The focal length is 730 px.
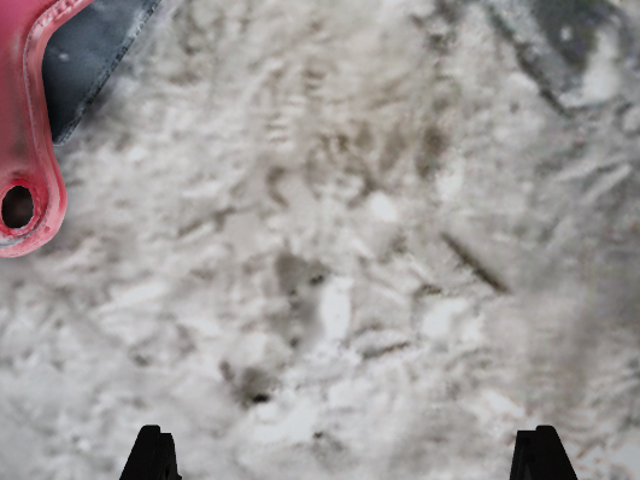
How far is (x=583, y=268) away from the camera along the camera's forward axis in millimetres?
254

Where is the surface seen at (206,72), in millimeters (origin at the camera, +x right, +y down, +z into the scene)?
(-41, -60, 264)

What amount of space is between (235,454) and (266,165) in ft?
0.330

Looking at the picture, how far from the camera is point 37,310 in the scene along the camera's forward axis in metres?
0.249

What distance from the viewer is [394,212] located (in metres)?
0.258

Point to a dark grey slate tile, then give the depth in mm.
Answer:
(86,42), 256 mm

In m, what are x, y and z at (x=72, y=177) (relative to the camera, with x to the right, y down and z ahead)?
(-0.087, -0.022, 0.260)

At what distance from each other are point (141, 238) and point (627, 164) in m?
0.173

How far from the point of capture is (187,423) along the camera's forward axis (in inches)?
9.76

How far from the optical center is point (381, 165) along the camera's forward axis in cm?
26.0

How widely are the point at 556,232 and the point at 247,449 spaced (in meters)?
0.132

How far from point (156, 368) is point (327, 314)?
61mm

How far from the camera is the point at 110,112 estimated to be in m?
0.259

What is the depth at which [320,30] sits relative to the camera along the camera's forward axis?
0.871 feet

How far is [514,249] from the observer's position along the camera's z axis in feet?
0.842
